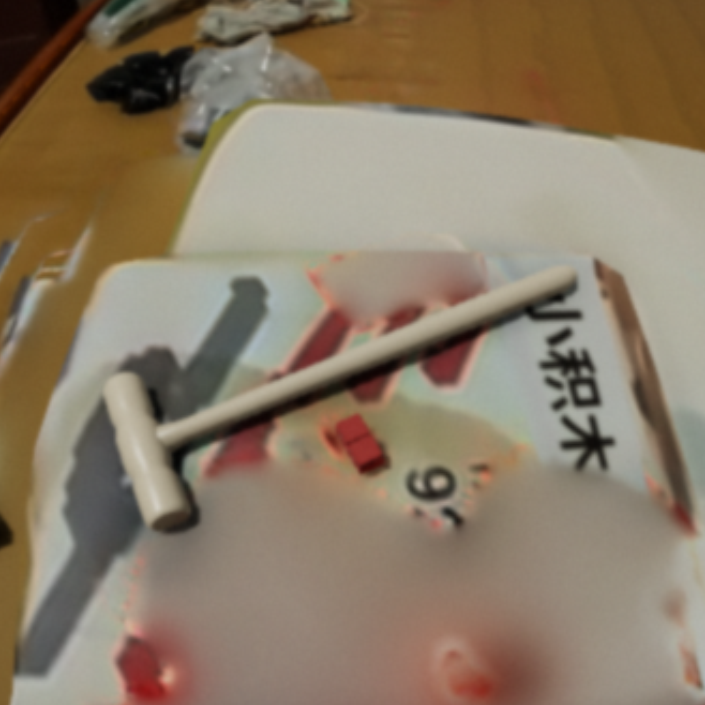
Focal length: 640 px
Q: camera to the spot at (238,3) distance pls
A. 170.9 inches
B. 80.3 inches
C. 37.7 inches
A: C. 37.7 inches
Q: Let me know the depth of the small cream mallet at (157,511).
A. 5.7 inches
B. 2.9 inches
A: A. 5.7 inches
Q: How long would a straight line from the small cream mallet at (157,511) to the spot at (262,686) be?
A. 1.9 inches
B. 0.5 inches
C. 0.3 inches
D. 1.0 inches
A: A. 1.9 inches
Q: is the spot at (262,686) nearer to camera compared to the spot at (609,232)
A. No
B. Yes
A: B. Yes
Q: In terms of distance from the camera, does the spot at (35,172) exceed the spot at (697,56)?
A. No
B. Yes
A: A. No
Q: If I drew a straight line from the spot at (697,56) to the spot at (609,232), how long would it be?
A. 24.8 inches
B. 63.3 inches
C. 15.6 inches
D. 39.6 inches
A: D. 39.6 inches
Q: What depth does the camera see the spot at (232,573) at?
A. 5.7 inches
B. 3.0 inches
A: A. 5.7 inches
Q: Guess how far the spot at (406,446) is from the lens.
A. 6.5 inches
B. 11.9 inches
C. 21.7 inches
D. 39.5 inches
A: A. 6.5 inches
